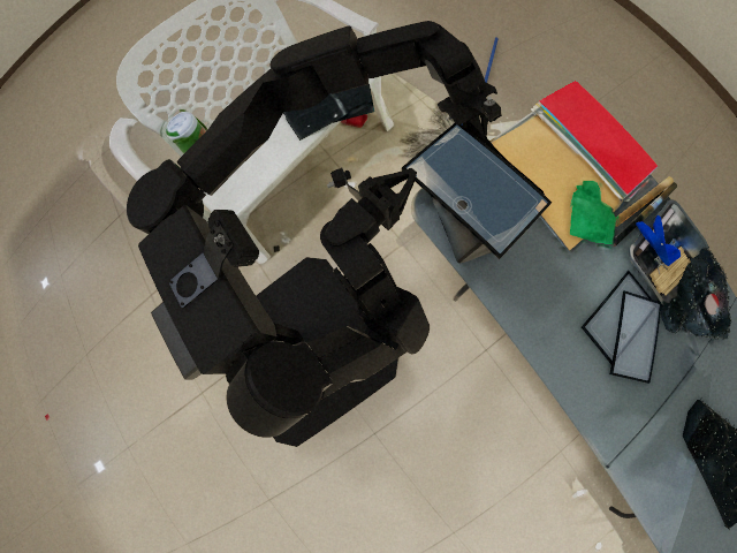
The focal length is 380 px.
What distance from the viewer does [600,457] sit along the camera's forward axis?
2.637 ft

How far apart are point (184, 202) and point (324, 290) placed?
0.923 m

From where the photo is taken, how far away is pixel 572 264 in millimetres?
934

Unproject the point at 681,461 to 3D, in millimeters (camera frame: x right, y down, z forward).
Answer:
(938, 555, 758)

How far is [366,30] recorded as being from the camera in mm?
1321

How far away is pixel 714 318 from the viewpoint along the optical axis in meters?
0.788

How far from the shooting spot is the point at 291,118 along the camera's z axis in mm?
1475

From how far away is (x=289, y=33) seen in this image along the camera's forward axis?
1494mm

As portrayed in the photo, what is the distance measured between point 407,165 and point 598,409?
2.625ft

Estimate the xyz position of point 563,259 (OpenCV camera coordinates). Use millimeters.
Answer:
(536, -46, 940)

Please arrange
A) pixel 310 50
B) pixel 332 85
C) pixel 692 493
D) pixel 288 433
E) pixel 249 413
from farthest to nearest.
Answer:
pixel 288 433, pixel 692 493, pixel 332 85, pixel 310 50, pixel 249 413

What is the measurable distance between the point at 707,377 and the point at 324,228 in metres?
1.206

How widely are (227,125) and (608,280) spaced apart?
40.06 inches

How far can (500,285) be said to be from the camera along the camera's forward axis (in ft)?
3.092

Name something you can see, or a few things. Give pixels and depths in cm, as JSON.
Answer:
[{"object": "white plastic chair", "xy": [182, 22], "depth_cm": 111.1}, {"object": "crumpled green sheet", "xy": [587, 209], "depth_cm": 93.4}, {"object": "tan rectangular board", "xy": [533, 150], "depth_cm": 100.0}, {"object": "black fringed decoration", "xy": [716, 326], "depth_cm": 79.4}, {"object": "black-framed rectangular panel", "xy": [504, 209], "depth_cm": 61.6}, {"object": "red rectangular sheet", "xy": [610, 136], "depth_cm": 97.2}]

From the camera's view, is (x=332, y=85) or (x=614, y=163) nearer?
(x=332, y=85)

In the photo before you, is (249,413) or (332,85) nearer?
(249,413)

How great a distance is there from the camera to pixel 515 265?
0.950m
